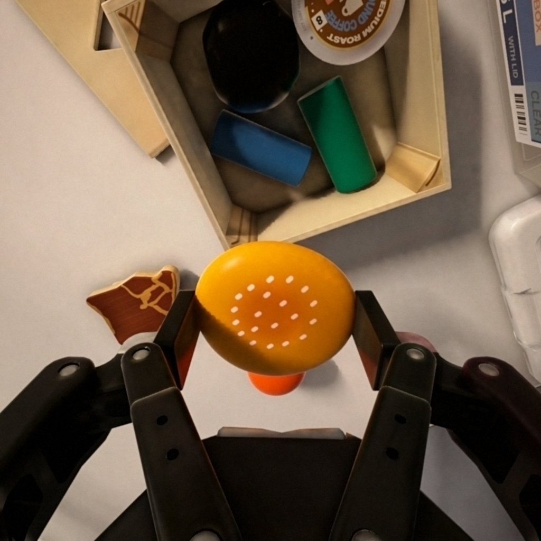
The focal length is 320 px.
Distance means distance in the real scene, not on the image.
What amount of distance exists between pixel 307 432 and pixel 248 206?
18.2 centimetres

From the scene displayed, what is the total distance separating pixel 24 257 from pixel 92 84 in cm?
15.3

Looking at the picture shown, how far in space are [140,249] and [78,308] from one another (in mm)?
87

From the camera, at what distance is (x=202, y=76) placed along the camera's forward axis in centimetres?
19.2

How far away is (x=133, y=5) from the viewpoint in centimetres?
13.0

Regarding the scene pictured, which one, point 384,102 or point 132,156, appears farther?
point 132,156

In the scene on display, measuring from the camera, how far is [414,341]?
0.357ft

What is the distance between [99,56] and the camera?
0.631 feet

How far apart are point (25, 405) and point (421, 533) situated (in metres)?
0.091

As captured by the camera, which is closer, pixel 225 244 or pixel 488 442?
pixel 488 442

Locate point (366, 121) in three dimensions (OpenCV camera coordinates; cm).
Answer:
(6.3, -9.8, 20.7)

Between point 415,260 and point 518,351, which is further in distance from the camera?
point 518,351

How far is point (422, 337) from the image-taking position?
0.110 meters

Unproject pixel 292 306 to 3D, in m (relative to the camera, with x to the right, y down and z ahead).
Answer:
(0.009, 0.014, 0.124)

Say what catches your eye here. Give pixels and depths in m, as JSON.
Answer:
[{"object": "toy bun", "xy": [311, 301], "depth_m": 0.124}, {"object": "blue cylinder", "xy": [239, 149], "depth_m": 0.188}]

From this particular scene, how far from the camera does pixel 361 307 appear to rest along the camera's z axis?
0.126 m

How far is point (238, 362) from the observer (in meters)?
0.141

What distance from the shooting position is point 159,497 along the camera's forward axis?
55 mm
